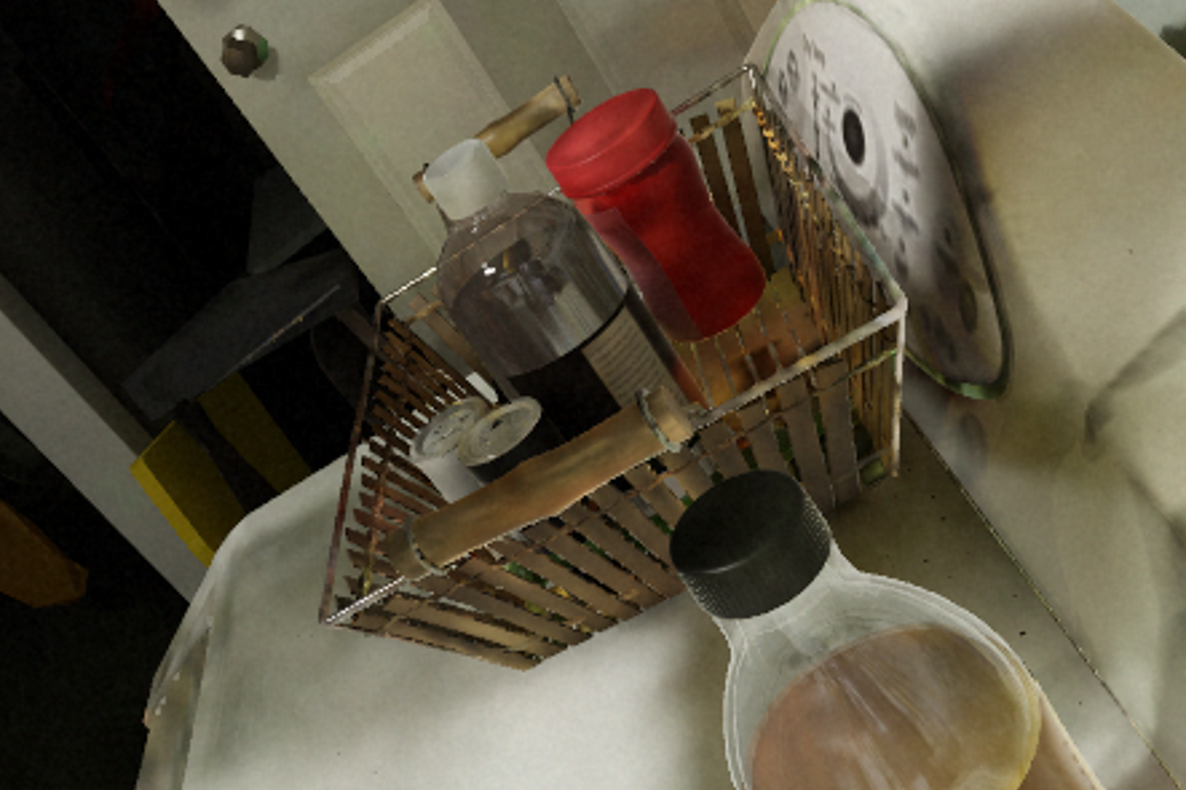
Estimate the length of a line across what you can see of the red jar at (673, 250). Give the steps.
Real span ≈ 5.6 cm
Edges: (632, 278), (722, 218)
Apparent span = sqrt((722 - 632)^2 + (278 - 218)^2) = 108 px
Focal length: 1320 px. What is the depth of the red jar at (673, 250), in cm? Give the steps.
Distance = focal length * real span / apparent span = 1320 * 5.6 / 108 = 68.4 cm
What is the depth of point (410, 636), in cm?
55.6
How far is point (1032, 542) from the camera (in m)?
0.457
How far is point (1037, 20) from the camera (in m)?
0.474
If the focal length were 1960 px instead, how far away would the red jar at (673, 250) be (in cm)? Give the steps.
Distance = focal length * real span / apparent span = 1960 * 5.6 / 108 = 101.6 cm
